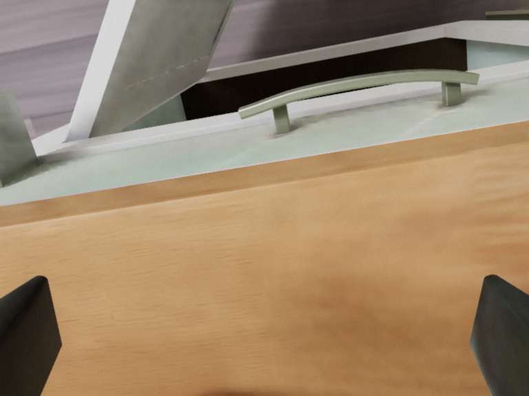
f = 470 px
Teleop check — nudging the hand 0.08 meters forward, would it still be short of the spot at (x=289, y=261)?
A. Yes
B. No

B.

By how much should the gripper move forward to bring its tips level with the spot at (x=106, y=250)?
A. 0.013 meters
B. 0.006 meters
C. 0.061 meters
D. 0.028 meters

C.

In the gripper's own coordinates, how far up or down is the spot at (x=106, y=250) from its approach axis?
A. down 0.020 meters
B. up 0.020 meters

A.

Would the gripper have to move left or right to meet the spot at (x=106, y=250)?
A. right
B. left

B.

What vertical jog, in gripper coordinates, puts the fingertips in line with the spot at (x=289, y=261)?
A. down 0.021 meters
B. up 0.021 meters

A.

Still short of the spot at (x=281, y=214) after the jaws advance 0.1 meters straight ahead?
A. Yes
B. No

B.

